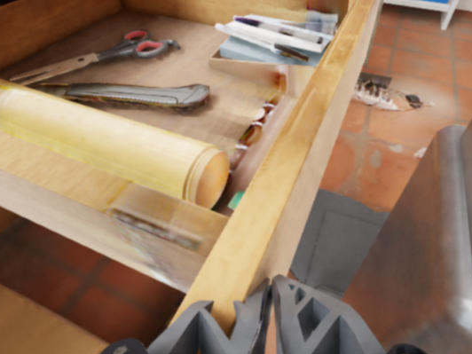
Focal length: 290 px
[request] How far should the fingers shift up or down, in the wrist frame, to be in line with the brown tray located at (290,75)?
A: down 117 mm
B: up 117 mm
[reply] B: up 117 mm
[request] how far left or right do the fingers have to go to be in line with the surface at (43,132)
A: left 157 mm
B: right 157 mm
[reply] A: left 157 mm
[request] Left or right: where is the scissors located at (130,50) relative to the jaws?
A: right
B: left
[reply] B: left
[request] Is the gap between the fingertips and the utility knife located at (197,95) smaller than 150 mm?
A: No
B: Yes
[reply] A: No
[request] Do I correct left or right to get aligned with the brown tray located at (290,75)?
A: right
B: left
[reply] A: right
